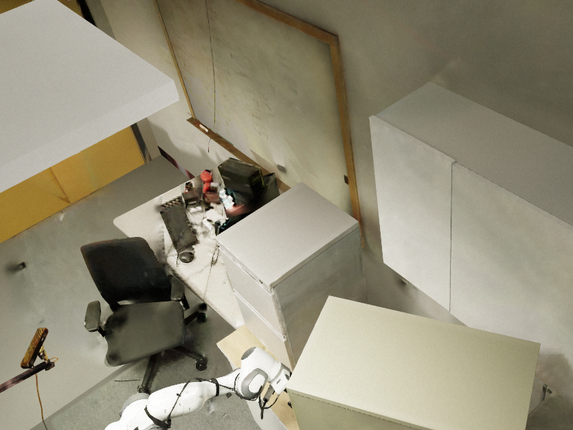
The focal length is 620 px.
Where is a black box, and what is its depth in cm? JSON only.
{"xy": [247, 180], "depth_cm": 347.9}
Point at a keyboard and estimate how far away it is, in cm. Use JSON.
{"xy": [178, 229], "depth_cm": 389.8}
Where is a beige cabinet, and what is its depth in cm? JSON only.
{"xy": [398, 426], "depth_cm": 185.2}
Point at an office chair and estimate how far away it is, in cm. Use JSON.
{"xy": [129, 272], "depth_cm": 365.8}
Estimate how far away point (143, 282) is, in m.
3.72
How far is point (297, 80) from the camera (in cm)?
300.2
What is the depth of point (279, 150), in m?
3.61
